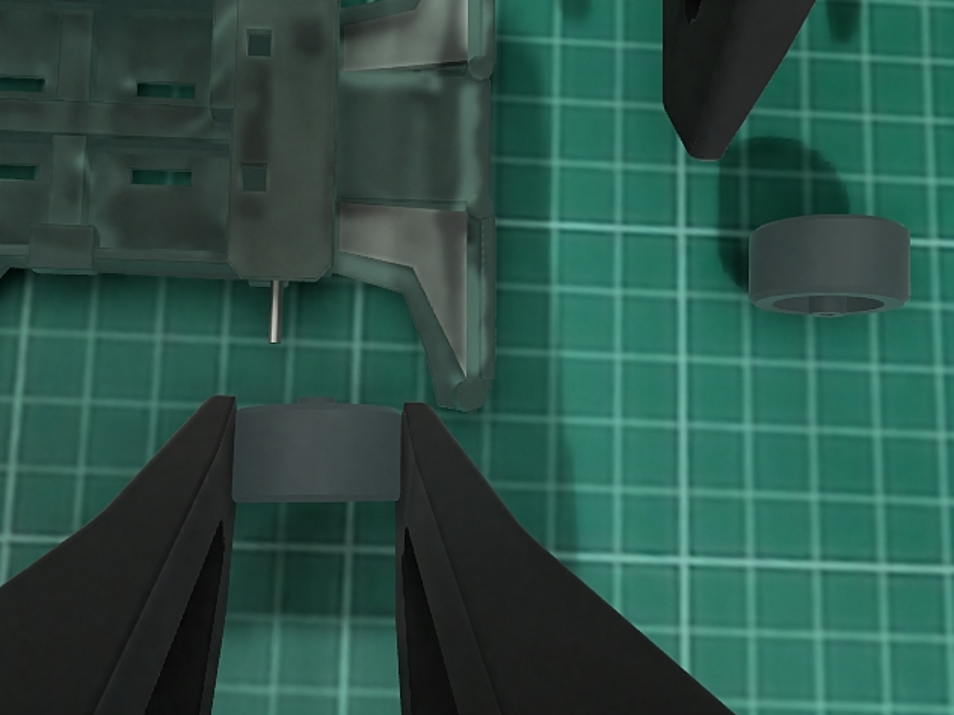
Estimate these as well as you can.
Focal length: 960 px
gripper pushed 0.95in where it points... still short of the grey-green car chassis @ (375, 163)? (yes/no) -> yes
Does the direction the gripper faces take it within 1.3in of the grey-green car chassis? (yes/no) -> yes
